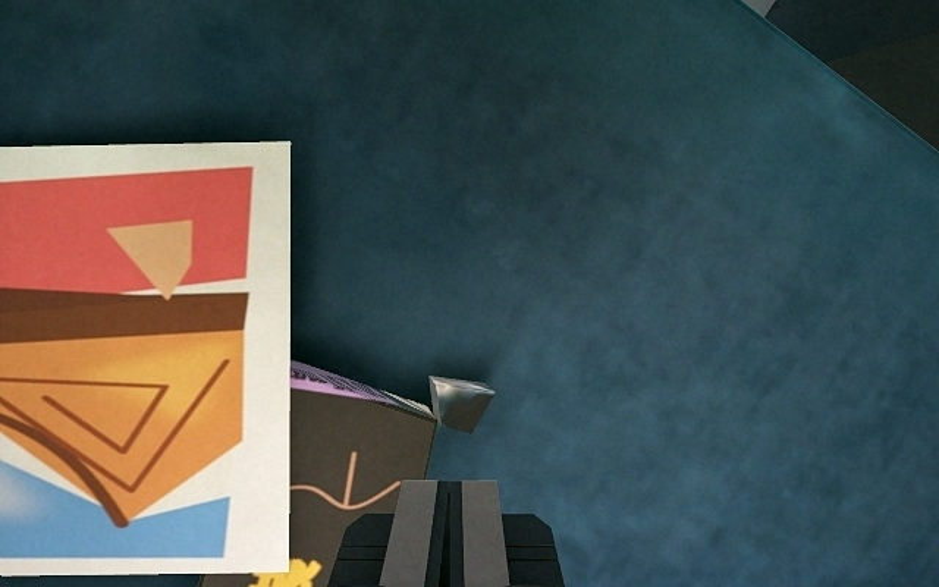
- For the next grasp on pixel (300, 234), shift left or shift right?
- Left
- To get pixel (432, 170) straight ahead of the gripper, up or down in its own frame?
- Up
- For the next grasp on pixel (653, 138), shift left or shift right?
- Right
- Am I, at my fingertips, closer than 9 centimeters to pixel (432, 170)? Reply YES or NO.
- NO
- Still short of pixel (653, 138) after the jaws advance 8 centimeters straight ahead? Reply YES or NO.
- YES
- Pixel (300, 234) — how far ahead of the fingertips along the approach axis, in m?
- 0.115 meters
